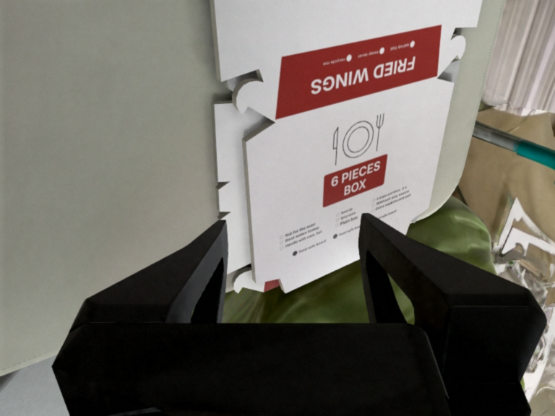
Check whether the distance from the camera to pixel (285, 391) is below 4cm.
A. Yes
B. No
B

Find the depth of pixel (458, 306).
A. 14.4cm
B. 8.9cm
B

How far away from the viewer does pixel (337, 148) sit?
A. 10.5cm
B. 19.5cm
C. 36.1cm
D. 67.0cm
C

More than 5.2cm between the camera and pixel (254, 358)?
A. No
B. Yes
B

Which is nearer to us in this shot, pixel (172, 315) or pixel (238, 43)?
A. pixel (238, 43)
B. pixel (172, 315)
B

